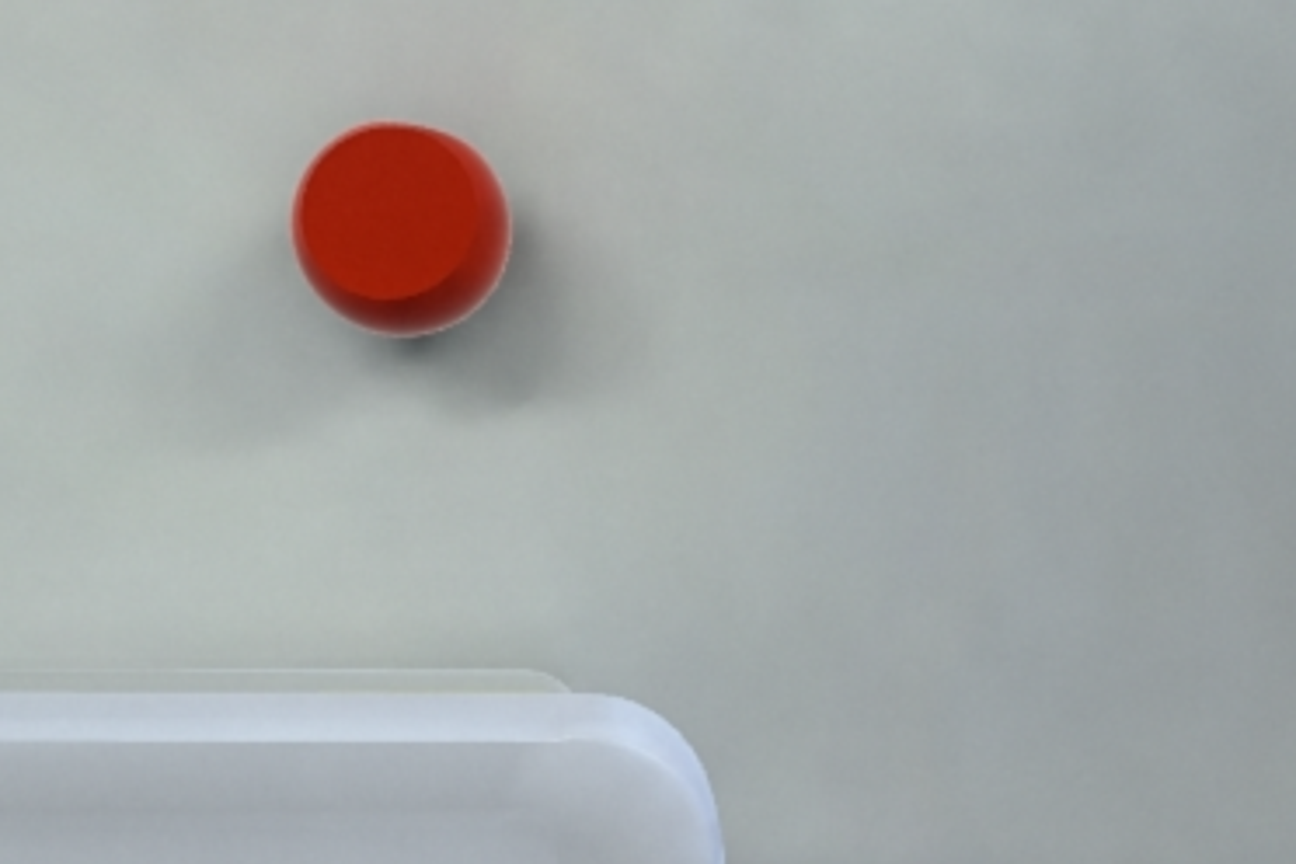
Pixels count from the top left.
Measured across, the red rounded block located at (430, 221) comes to 0.053 metres.
